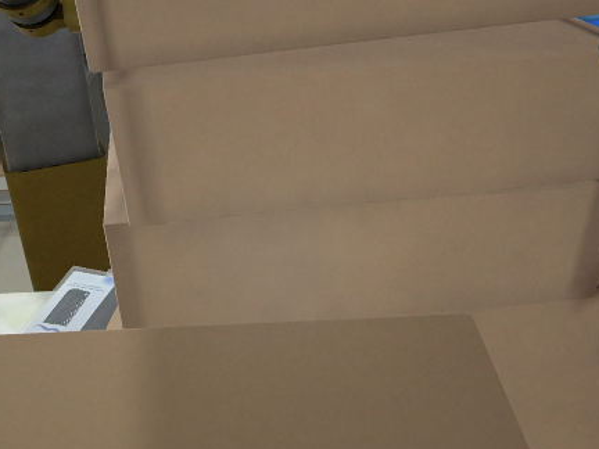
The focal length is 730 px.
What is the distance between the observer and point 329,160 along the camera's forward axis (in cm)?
30.1

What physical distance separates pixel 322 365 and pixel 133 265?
10.7 cm

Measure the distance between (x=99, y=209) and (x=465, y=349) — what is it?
3.389 ft

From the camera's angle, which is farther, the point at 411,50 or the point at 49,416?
the point at 411,50

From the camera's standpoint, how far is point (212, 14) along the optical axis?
0.909ft

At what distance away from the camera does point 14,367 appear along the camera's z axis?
251mm

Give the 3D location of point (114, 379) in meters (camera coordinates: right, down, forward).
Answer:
(-0.063, 0.052, 0.245)

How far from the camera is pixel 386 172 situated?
30.9 centimetres

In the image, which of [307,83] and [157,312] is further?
[157,312]

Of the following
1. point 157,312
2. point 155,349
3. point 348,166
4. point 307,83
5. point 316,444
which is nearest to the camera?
point 316,444

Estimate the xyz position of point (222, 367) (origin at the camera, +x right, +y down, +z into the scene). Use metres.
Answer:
(-0.026, 0.049, 0.249)

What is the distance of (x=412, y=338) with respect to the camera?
0.262 metres

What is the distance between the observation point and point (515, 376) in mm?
386

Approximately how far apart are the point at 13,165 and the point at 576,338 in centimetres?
96.6

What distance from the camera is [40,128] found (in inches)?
44.27

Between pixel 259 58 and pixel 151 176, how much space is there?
2.50 inches

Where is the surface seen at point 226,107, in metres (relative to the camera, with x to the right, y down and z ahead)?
(-0.028, -0.044, 0.280)

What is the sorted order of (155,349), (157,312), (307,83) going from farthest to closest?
(157,312)
(307,83)
(155,349)

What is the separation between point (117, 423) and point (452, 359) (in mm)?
114

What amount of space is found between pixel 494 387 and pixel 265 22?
15.6cm

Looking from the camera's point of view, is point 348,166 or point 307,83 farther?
point 348,166

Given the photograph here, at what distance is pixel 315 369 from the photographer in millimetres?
248

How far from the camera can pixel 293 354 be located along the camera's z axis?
0.255m
